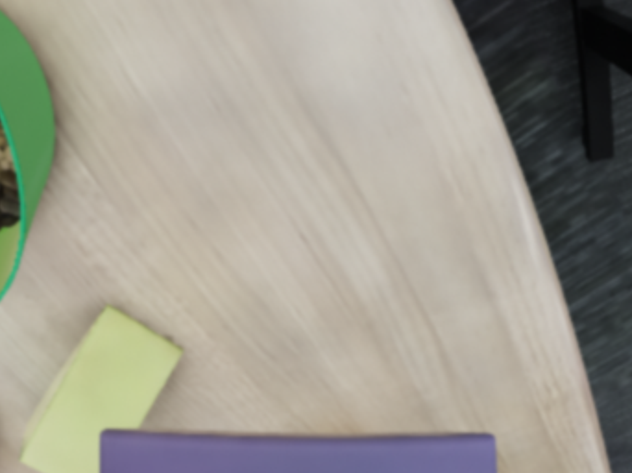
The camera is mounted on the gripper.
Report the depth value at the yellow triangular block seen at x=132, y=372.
21.8 centimeters.
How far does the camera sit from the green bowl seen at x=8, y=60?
14.1 centimeters.
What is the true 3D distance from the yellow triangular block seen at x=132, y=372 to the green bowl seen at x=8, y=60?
12.9 centimeters.
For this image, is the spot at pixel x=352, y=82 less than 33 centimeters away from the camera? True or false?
True.
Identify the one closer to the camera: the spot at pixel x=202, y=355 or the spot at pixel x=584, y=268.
The spot at pixel x=202, y=355.
